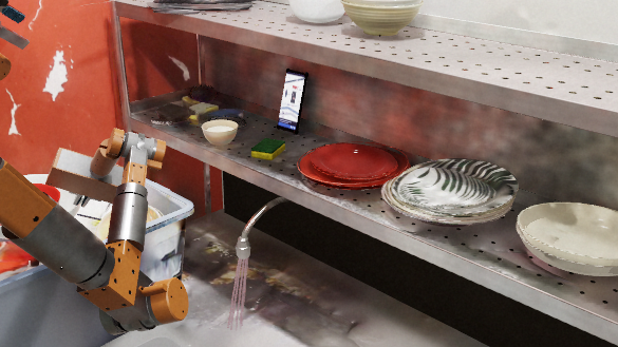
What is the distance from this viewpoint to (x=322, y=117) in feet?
5.419

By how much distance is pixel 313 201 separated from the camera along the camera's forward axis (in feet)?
4.427

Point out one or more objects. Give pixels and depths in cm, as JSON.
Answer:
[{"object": "phone", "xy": [292, 82], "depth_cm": 166.3}, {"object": "beige bowl", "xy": [350, 0], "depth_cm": 124.9}, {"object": "cream dish", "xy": [588, 245], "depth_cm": 113.0}, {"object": "black plastic bags", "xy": [171, 3], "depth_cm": 154.4}, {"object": "cream dishes", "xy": [558, 262], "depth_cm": 104.4}, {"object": "red plate", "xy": [357, 154], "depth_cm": 147.9}]

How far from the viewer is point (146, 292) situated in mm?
901

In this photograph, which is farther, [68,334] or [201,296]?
[201,296]

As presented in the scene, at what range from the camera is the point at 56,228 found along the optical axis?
754 millimetres

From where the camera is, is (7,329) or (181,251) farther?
(181,251)

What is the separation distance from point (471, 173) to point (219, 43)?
88.3cm

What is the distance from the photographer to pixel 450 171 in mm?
1324

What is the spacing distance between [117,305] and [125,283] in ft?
0.109

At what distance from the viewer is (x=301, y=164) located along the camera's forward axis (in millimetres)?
1416

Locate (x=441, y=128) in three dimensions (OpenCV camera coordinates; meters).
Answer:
(0.290, -0.100, 1.408)

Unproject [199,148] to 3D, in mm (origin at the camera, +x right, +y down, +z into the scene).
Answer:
(-270, -63, 1585)

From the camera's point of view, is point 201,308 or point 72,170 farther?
point 201,308

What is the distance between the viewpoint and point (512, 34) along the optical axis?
4.019 feet

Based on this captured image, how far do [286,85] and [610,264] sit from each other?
36.50 inches

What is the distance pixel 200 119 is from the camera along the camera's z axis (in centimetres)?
175.4

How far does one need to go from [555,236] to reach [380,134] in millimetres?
509
